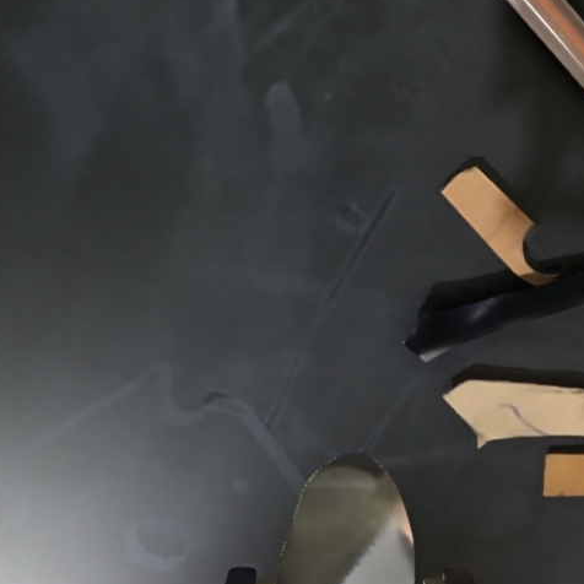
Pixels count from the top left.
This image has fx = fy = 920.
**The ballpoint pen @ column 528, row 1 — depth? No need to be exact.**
Around 19 centimetres

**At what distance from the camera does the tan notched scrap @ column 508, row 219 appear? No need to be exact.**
Around 21 centimetres

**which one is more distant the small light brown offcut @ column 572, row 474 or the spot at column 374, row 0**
The small light brown offcut @ column 572, row 474

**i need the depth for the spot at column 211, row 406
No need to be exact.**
Around 23 centimetres

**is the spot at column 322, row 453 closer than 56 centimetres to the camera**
Yep

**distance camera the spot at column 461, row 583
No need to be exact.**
Around 14 centimetres

